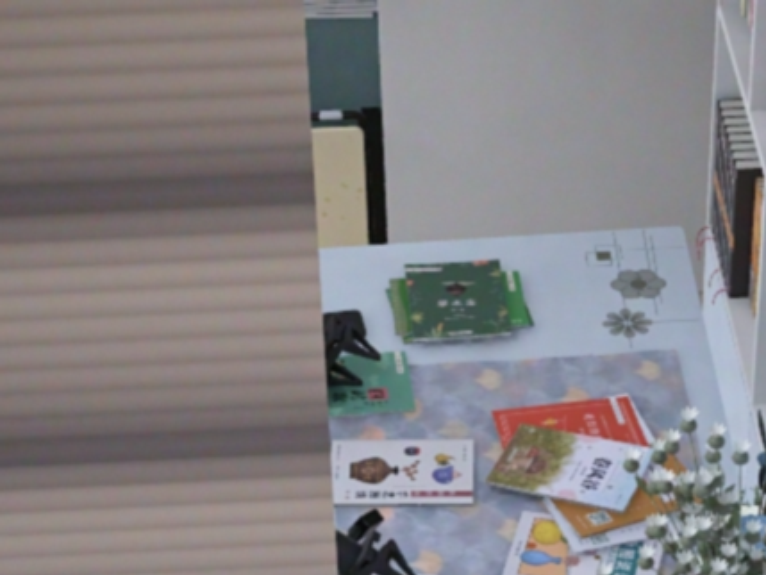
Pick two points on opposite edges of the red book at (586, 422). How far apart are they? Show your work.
True span ~ 23.4 cm
Edge pixels: (494, 424), (638, 422)
Span in the image = sqrt((638 - 494)**2 + (424 - 422)**2) = 144 px
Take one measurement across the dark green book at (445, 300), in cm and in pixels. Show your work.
True span ~ 16.7 cm
Edge pixels: (408, 303), (505, 297)
Span in the image = sqrt((505 - 408)**2 + (303 - 297)**2) = 97 px
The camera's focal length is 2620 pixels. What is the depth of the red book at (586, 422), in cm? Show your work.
Distance from the camera = focal length * true span / span in the image = 2620 * 23.4 / 144 = 425.7 cm
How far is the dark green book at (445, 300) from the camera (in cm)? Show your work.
Distance from the camera = focal length * true span / span in the image = 2620 * 16.7 / 97 = 451.1 cm
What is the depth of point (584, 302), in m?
4.571
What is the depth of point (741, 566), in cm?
298.2
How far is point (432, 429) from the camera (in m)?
4.283
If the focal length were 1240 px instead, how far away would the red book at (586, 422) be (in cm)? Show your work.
Distance from the camera = focal length * true span / span in the image = 1240 * 23.4 / 144 = 201.5 cm
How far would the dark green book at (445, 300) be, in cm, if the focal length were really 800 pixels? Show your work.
Distance from the camera = focal length * true span / span in the image = 800 * 16.7 / 97 = 137.7 cm
